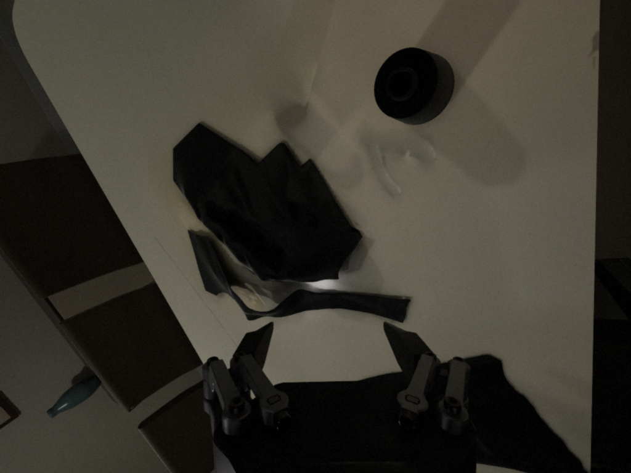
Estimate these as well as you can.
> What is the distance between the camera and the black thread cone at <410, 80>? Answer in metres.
Around 0.198 m
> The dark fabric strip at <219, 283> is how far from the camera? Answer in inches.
Around 25.2 in
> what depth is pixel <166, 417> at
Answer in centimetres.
Around 113.0 cm
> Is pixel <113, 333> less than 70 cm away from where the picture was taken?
Nope
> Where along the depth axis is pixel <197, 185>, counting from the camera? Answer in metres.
Around 0.488 m
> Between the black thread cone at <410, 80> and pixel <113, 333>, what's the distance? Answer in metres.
Around 1.320 m
